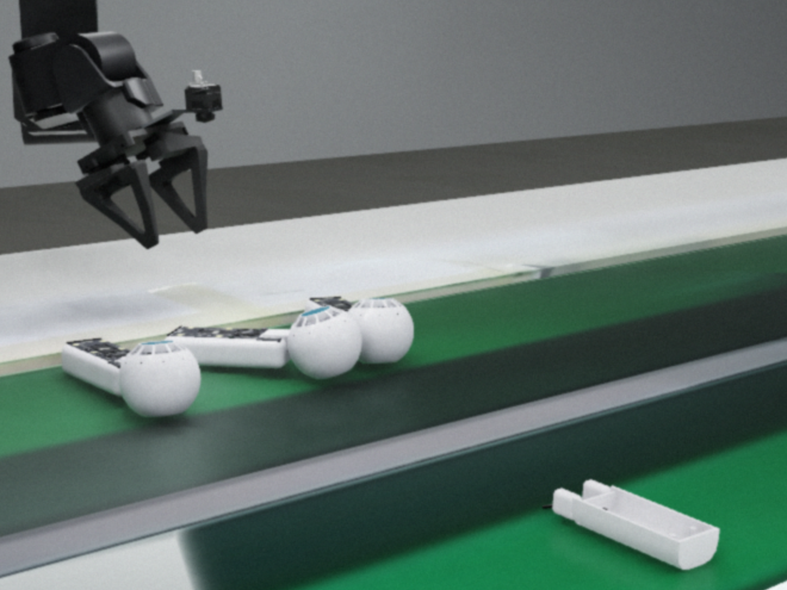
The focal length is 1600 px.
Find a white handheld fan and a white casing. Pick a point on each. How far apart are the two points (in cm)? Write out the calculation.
White handheld fan: pixel (322, 356), depth ≈ 138.1 cm
White casing: pixel (650, 526), depth ≈ 110.1 cm
Gap in the image plane ≈ 25.8 cm
Depth gap = 138.1 − 110.1 = 28.0 cm
Total distance = √(gap in the image plane² + depth gap²) = √(25.8² + 28.0²) = 38.1 cm
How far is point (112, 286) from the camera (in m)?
1.654
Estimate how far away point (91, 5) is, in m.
1.798
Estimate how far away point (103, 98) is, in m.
1.465
